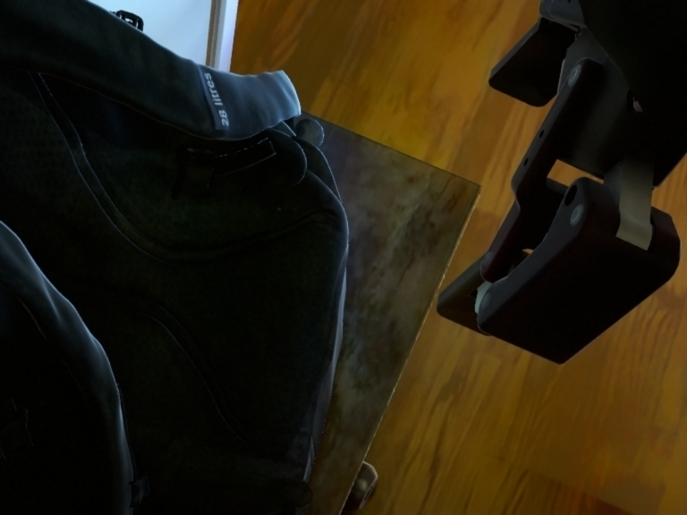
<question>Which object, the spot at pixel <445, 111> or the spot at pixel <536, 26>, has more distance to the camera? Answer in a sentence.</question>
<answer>The spot at pixel <445, 111> is the more distant one.</answer>
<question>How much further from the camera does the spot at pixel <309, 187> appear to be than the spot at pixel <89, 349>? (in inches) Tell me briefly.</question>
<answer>Just about 7.4 inches.</answer>
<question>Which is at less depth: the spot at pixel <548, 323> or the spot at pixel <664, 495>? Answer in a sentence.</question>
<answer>It's the spot at pixel <548, 323>.</answer>
